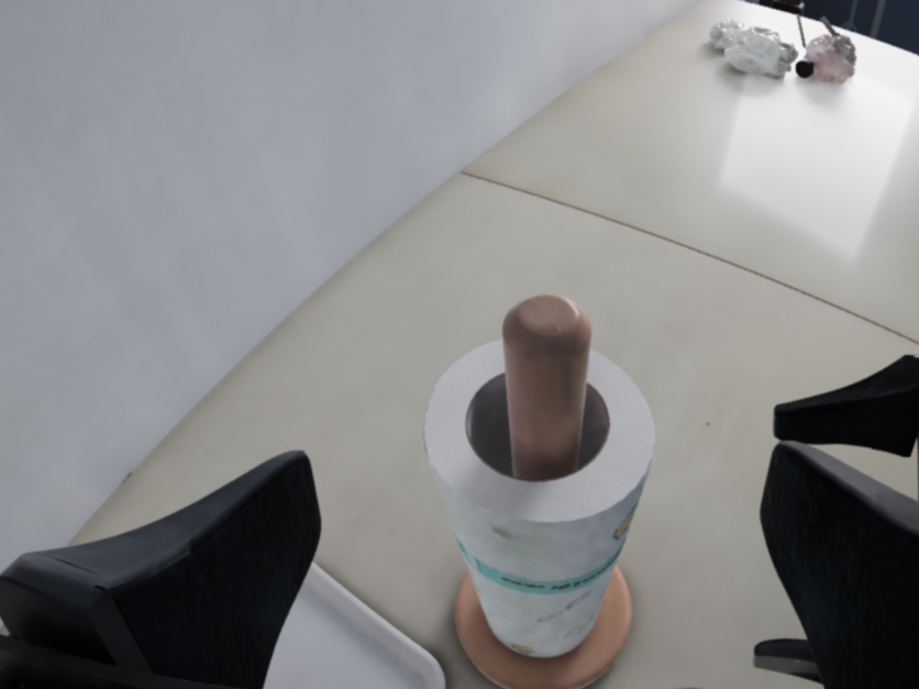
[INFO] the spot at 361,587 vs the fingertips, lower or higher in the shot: Lower.
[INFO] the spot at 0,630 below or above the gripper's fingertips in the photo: Below.
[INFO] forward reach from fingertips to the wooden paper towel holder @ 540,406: 5 cm.
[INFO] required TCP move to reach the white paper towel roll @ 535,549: 0 cm to the left, 6 cm down and 6 cm forward.
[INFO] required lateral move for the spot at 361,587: Left.
